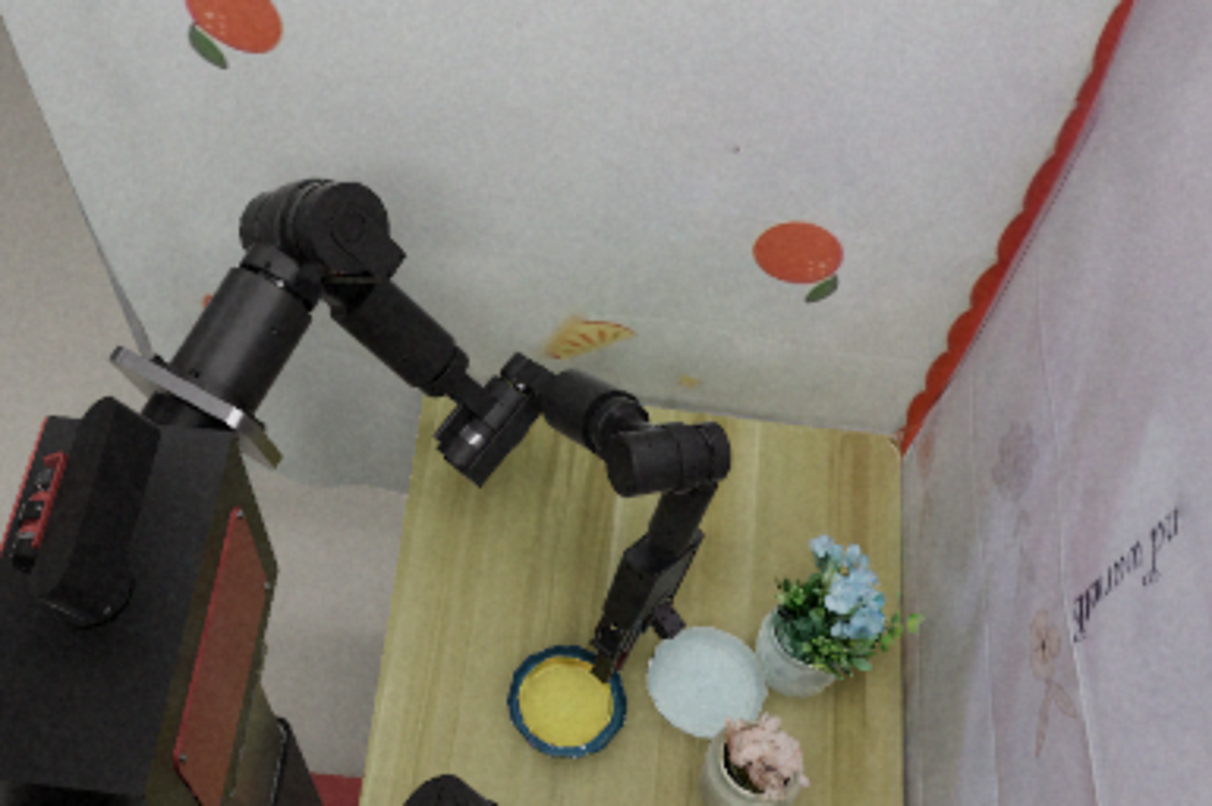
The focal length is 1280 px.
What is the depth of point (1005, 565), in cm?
124.3
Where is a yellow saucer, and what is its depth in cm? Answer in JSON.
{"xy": [546, 703], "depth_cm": 150.5}
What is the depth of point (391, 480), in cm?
207.6
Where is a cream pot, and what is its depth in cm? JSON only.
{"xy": [735, 779], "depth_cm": 137.0}
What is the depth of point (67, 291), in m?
2.82
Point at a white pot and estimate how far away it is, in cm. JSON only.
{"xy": [813, 653], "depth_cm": 138.5}
